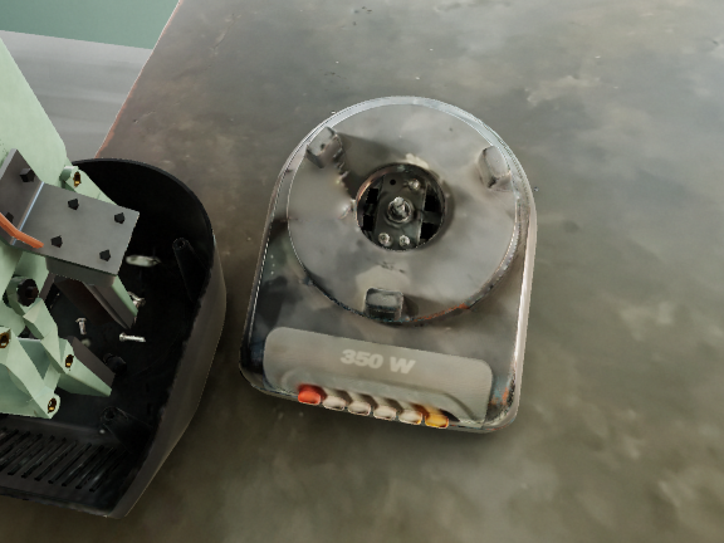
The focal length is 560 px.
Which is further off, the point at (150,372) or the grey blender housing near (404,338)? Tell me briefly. The farther one is the point at (150,372).
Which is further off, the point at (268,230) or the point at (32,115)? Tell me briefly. The farther one is the point at (268,230).
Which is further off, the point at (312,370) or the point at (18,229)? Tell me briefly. The farther one is the point at (312,370).
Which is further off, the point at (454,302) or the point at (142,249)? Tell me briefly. The farther one is the point at (142,249).
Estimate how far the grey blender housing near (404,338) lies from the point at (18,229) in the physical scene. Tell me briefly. approx 17cm
